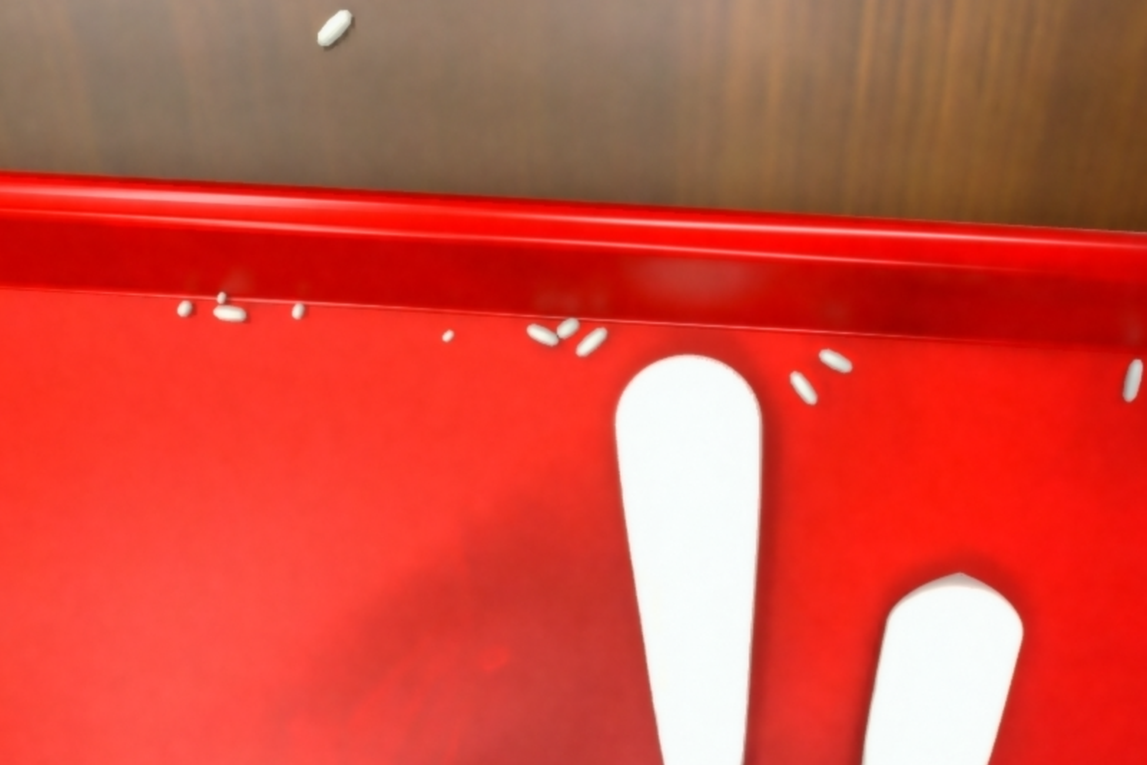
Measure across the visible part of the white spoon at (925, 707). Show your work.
Actual size: about 2.2 cm
Edges: (872, 693), (997, 726)
Size in pixels = sqrt((997 - 872)^2 + (726 - 693)^2) = 129 px
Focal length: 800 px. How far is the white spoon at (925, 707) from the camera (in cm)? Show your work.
Depth = focal length * actual size / size in pixels = 800 * 2.2 / 129 = 13.6 cm
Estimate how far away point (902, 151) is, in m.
0.11
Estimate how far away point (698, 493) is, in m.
0.12
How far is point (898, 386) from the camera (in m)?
0.12
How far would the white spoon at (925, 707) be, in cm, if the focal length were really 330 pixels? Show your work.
Depth = focal length * actual size / size in pixels = 330 * 2.2 / 129 = 5.6 cm
